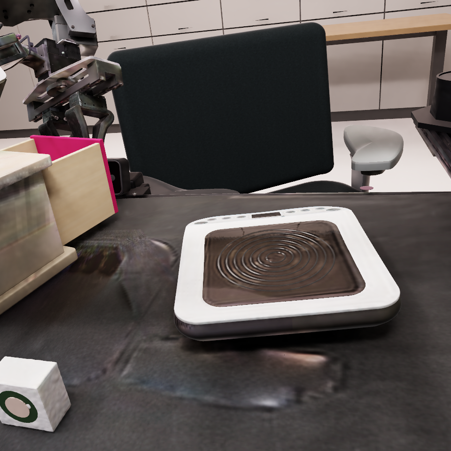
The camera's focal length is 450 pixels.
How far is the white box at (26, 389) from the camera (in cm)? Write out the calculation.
Actual size ≈ 4.1 cm
Edges: (22, 426), (31, 359)
Apparent size = √((31 − 22)² + (426 − 359)²) = 68 px
Depth = focal length × actual size / apparent size = 450 × 4.1 / 68 = 27.1 cm
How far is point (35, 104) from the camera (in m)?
0.57
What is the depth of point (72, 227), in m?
0.47
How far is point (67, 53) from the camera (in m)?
0.53
